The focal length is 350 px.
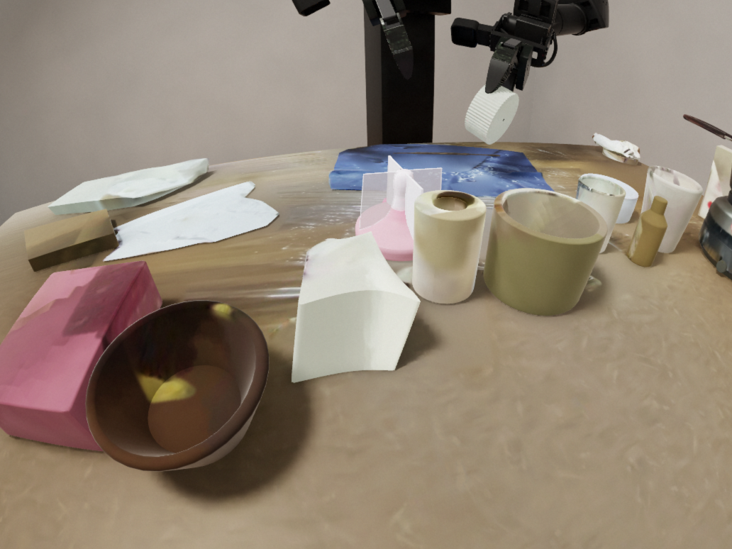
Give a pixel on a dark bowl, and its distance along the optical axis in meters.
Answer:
(170,417), 0.174 meters

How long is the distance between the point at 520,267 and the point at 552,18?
55.2cm

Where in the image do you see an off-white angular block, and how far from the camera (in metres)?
(370, 331), 0.210 metres

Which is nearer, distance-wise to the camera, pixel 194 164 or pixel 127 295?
pixel 127 295

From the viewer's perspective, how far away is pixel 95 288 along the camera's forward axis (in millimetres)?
218

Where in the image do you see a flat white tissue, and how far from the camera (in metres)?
(164,234), 0.376 metres

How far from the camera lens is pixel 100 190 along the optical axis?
0.477 metres

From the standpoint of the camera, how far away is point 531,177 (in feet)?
1.645

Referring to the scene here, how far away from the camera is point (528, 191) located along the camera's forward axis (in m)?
0.278

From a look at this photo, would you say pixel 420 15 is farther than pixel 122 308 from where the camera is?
Yes

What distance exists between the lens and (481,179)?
48.8 centimetres

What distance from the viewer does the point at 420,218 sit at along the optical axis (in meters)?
0.237

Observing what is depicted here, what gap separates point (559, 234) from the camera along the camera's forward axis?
11.34 inches

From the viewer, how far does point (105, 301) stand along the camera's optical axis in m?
0.205

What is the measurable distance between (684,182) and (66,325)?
2.118 ft

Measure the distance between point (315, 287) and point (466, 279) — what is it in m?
0.118

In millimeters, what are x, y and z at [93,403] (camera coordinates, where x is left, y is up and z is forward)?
(146, -71, 138)

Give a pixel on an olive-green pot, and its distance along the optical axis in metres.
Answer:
[538,277], 0.230 metres

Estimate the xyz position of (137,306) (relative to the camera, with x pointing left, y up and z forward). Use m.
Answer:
(0.176, -0.026, 0.227)

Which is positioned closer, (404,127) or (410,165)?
(410,165)

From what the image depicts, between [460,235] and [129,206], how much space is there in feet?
1.691
